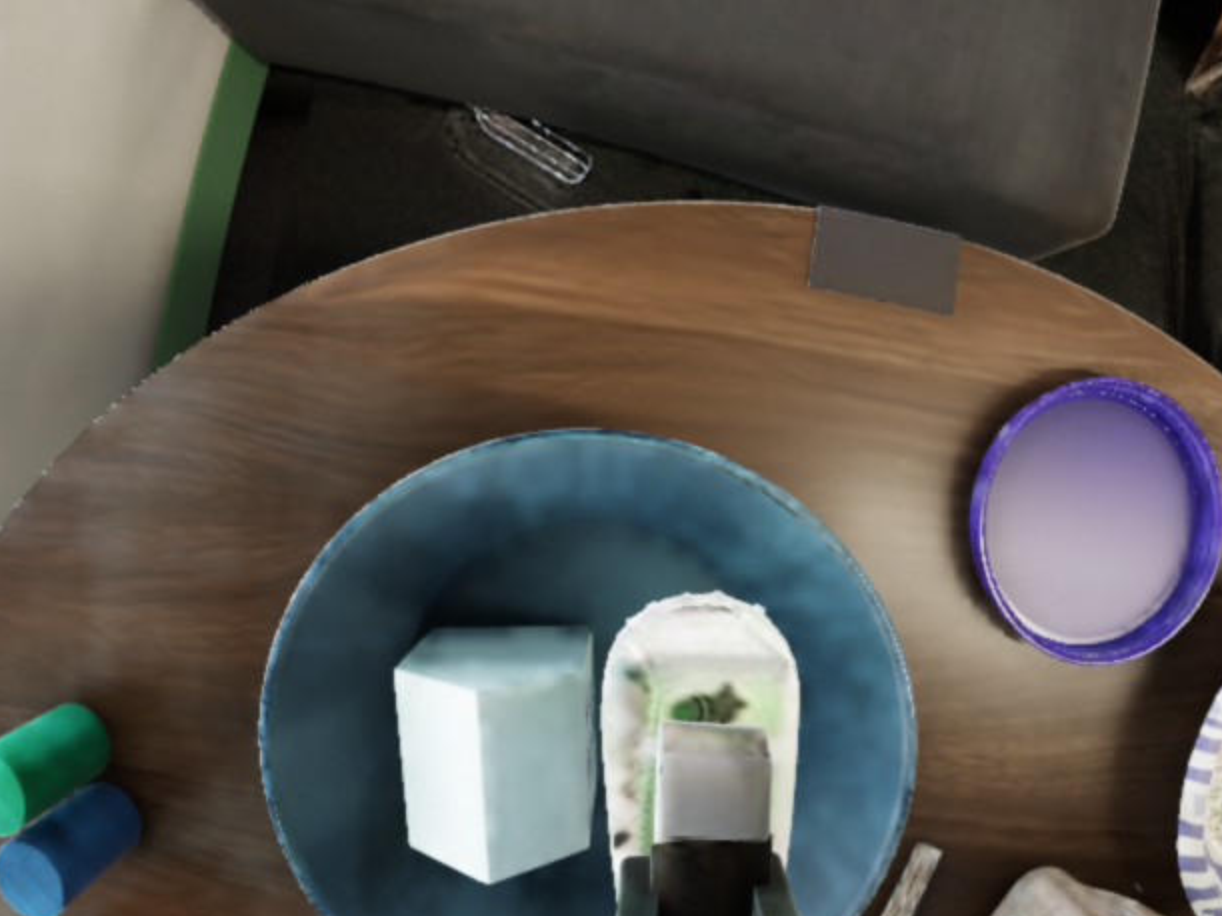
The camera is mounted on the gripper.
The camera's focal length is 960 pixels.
Q1. Determine the physical width of the toy carton. Measure in cm. No need to be exact.
A1. 5 centimeters

